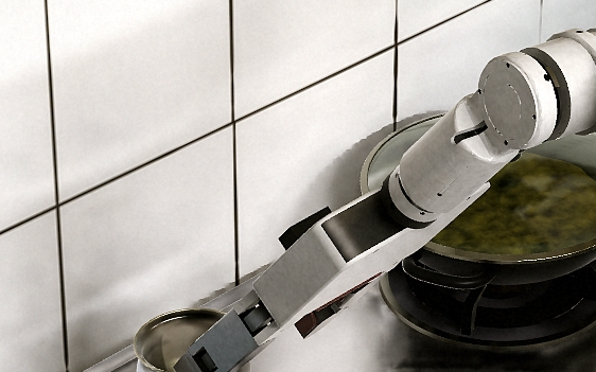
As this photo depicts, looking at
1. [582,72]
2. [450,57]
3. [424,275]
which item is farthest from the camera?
[450,57]

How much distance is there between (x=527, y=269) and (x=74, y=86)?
0.43m

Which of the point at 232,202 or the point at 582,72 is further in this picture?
the point at 232,202

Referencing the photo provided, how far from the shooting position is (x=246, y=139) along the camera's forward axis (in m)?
2.68

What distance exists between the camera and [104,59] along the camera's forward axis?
8.255ft

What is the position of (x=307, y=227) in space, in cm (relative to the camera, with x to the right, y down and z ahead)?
(0.7, 3.1, 227.6)

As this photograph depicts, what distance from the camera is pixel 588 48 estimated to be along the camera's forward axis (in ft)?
6.74

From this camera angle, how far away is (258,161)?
2707mm

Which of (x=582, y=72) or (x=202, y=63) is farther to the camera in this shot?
(x=202, y=63)

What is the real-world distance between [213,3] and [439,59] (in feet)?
1.06

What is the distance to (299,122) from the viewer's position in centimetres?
272.5

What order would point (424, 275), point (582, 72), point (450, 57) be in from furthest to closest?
point (450, 57), point (424, 275), point (582, 72)

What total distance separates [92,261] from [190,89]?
17.1 centimetres

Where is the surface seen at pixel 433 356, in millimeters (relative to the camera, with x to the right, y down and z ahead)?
(118, 149, 2632)

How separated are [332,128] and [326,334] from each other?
0.686 ft

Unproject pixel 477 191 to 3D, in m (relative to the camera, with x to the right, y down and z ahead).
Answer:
(0.132, 0.004, 2.213)

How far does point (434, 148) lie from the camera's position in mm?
2097

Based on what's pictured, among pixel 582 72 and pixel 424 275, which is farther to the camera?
pixel 424 275

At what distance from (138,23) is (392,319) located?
36.8 cm

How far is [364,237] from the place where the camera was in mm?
2151

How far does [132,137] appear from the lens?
2.58m

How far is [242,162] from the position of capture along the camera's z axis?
2693mm

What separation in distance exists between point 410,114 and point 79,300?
1.324 ft
